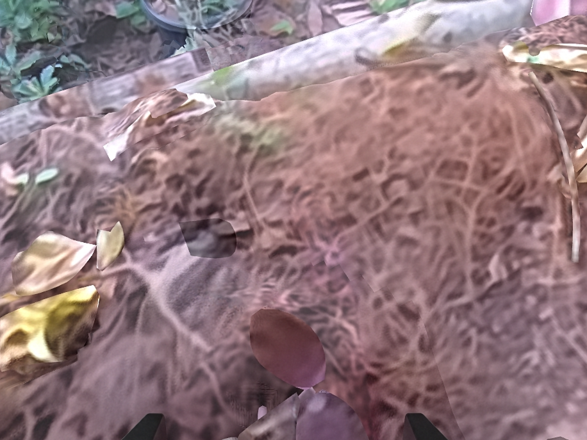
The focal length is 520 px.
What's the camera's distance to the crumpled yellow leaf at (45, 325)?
8 inches

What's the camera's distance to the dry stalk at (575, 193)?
9 inches

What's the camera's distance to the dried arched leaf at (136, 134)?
10 inches

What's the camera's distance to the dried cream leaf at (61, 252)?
9 inches

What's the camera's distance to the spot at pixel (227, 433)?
6 inches

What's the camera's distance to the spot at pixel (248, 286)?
9 inches

